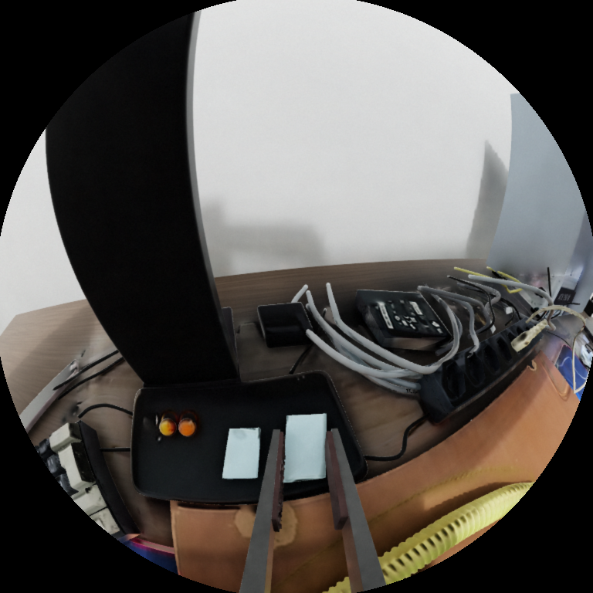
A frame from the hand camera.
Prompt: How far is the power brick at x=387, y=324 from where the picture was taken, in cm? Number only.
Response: 19.9

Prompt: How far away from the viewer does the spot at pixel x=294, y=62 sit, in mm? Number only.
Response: 169

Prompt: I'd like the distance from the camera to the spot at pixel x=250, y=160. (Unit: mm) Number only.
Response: 259

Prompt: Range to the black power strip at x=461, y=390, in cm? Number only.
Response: 12.2

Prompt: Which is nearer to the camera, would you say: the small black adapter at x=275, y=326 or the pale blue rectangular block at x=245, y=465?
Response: pale blue rectangular block

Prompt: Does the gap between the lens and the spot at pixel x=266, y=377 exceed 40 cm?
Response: no

